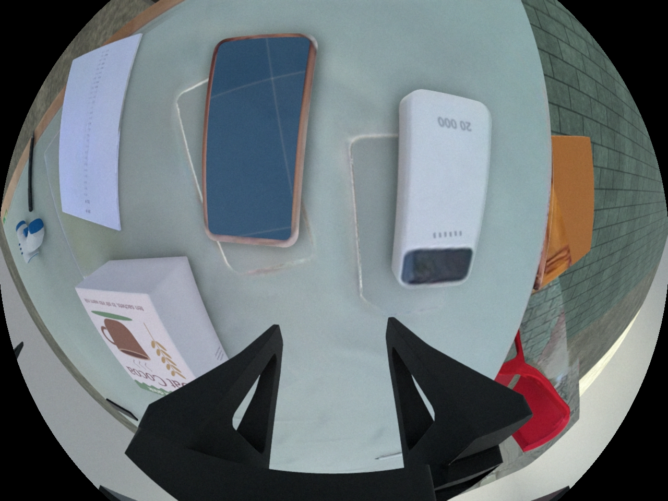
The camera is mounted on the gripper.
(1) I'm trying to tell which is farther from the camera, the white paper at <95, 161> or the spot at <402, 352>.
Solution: the white paper at <95, 161>
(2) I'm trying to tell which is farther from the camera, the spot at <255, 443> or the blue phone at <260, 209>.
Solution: the blue phone at <260, 209>
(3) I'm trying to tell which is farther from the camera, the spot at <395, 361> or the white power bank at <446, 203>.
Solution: the white power bank at <446, 203>
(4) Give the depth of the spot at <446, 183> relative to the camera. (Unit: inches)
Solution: 6 inches
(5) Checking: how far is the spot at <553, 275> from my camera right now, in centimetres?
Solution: 42 centimetres
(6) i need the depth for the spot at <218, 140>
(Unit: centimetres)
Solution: 14 centimetres
